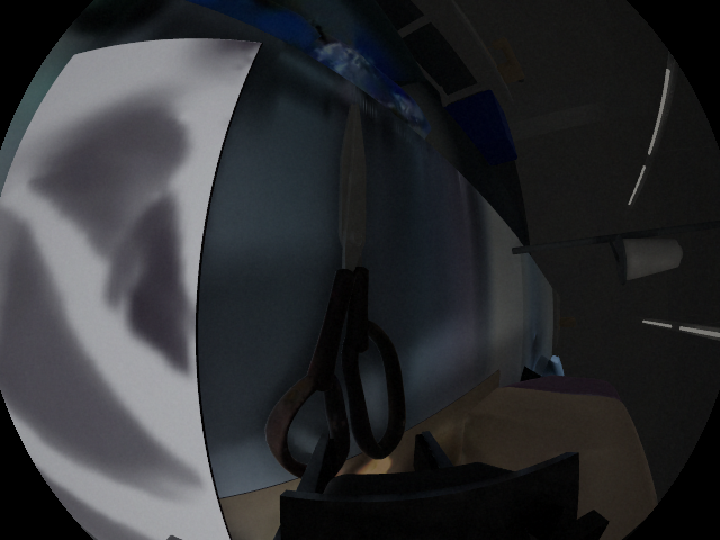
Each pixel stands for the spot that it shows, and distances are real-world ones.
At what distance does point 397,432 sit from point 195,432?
0.399ft

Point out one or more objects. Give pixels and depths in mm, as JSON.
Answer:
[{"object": "black handled scissors", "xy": [344, 289], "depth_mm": 127}]

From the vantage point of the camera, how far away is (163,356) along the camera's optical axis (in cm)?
7.2

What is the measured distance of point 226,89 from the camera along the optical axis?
9.4 centimetres

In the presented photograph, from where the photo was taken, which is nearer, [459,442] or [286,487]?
[286,487]

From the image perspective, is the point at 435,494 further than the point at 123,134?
No

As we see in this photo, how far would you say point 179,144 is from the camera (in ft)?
0.26

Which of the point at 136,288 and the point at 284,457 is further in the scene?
the point at 284,457

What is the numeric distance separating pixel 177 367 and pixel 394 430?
134mm

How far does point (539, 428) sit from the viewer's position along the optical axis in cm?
18.4

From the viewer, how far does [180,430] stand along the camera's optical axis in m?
0.07

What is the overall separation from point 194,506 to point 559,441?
28.1 cm

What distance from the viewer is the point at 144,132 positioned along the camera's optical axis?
6.9cm

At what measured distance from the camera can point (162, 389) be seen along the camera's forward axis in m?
0.07

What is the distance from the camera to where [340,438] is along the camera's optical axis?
11.5cm

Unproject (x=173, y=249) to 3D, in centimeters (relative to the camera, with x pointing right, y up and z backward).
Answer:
(-6.9, 0.8, -8.0)

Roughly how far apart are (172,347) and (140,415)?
0.03 meters

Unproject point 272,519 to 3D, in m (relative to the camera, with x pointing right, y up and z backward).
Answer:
(-0.046, -0.131, -0.087)
